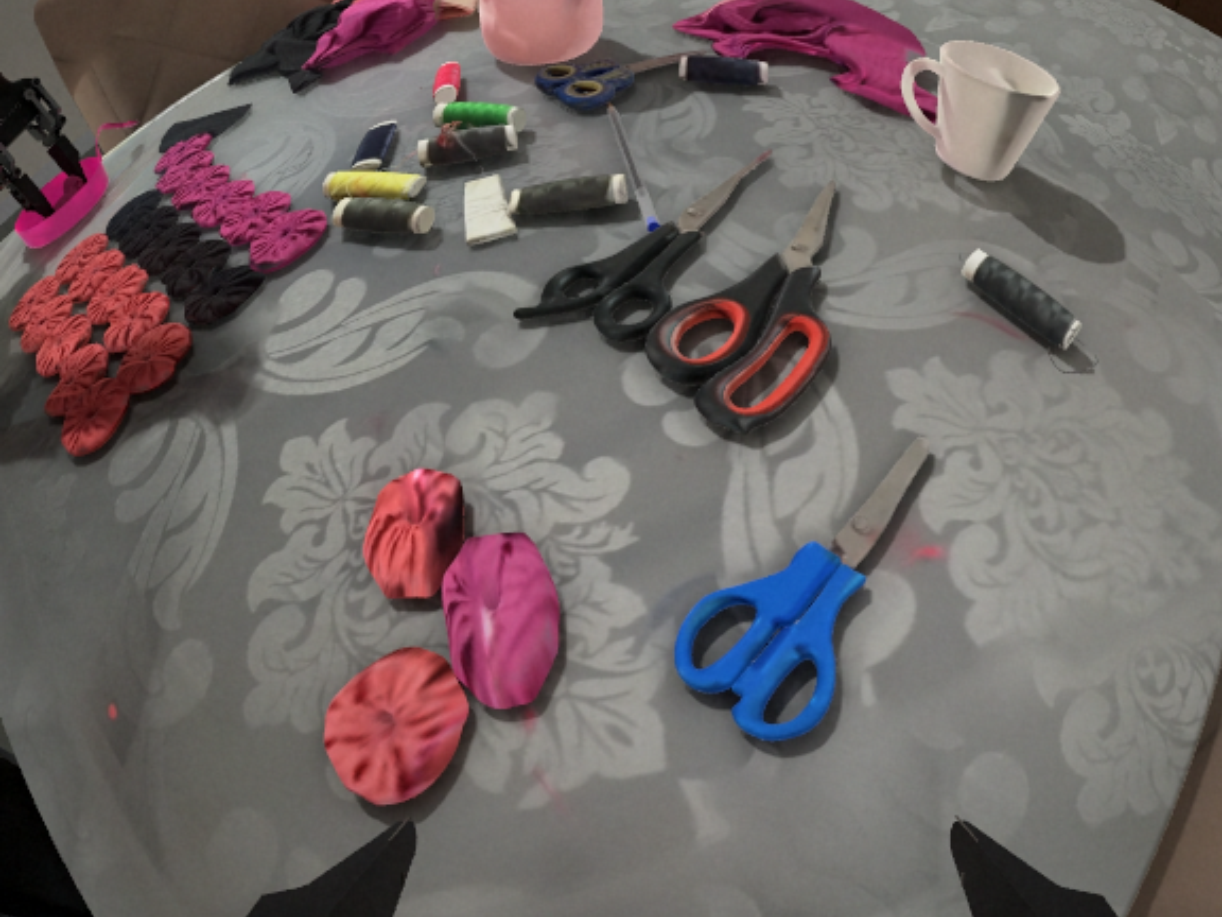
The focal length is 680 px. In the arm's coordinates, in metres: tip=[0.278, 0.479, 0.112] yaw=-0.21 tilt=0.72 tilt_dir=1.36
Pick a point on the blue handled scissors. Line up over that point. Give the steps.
Blue handled scissors: pixel (773, 665)
Going straight down, the gripper lands at: (679, 823)
Gap right in the picture ≈ 0.029 m
Gap up in the picture ≈ 0.048 m
Picture right, in the arm's axes = (cos(yaw), sin(yaw)) = (cos(-0.21), sin(-0.21)) = (0.978, -0.208)
Picture up, in the arm's axes = (-sin(yaw), cos(yaw)) = (0.208, 0.978)
Move = gap right × picture right + gap up × picture up = 0.029 × (0.978, -0.208) + 0.048 × (0.208, 0.978) = (0.038, 0.041) m
Target = tip + move = (0.278, 0.479) + (0.038, 0.041) = (0.316, 0.520) m
Length of the move = √(0.038² + 0.041²) = 0.056 m
Lined up already (within 0.02 m)? 0.056 ≥ 0.02, so no
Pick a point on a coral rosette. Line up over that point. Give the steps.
Coral rosette: pixel (419, 563)
Going straight down, the gripper lands at: (679, 823)
Gap right in the picture ≈ -0.090 m
Gap up in the picture ≈ 0.081 m
Picture right, in the arm's axes = (cos(yaw), sin(yaw)) = (cos(-0.21), sin(-0.21)) = (0.978, -0.208)
Picture up, in the arm's axes = (-sin(yaw), cos(yaw)) = (0.208, 0.978)
Move = gap right × picture right + gap up × picture up = -0.090 × (0.978, -0.208) + 0.081 × (0.208, 0.978) = (-0.071, 0.098) m
Target = tip + move = (0.278, 0.479) + (-0.071, 0.098) = (0.207, 0.577) m
Length of the move = √((-0.071)² + 0.098²) = 0.121 m
Lined up already (within 0.02 m)? 0.121 ≥ 0.02, so no
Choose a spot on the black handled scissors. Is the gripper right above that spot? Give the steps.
Black handled scissors: pixel (652, 266)
Going straight down, the gripper lands at: (679, 823)
Gap right in the picture ≈ -0.013 m
Gap up in the picture ≈ 0.227 m
Picture right, in the arm's axes = (cos(yaw), sin(yaw)) = (cos(-0.21), sin(-0.21)) = (0.978, -0.208)
Picture up, in the arm's axes = (-sin(yaw), cos(yaw)) = (0.208, 0.978)
Move = gap right × picture right + gap up × picture up = -0.013 × (0.978, -0.208) + 0.227 × (0.208, 0.978) = (0.035, 0.225) m
Target = tip + move = (0.278, 0.479) + (0.035, 0.225) = (0.313, 0.704) m
Length of the move = √(0.035² + 0.225²) = 0.228 m
Lined up (within 0.02 m)? 0.228 ≥ 0.02, so no
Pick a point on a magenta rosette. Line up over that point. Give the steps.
Magenta rosette: pixel (497, 578)
Going straight down, the gripper lands at: (679, 823)
Gap right in the picture ≈ -0.060 m
Gap up in the picture ≈ 0.076 m
Picture right, in the arm's axes = (cos(yaw), sin(yaw)) = (cos(-0.21), sin(-0.21)) = (0.978, -0.208)
Picture up, in the arm's axes = (-sin(yaw), cos(yaw)) = (0.208, 0.978)
Move = gap right × picture right + gap up × picture up = -0.060 × (0.978, -0.208) + 0.076 × (0.208, 0.978) = (-0.043, 0.087) m
Target = tip + move = (0.278, 0.479) + (-0.043, 0.087) = (0.235, 0.566) m
Length of the move = √((-0.043)² + 0.087²) = 0.097 m
Lined up already (within 0.02 m)? 0.097 ≥ 0.02, so no
